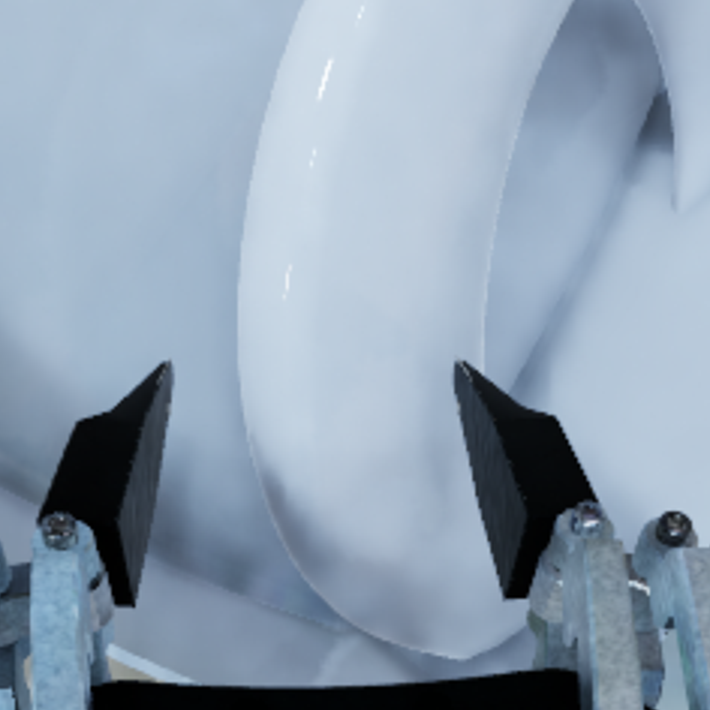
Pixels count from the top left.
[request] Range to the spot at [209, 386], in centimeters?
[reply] roughly 23.5 cm
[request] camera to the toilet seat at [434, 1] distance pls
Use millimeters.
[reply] roughly 140 mm
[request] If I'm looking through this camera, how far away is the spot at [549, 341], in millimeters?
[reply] roughly 389 mm
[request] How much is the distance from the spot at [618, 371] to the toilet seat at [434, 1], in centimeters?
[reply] roughly 24.6 cm
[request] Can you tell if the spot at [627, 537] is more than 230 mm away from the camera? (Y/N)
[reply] Y
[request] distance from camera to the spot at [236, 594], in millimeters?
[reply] roughly 267 mm
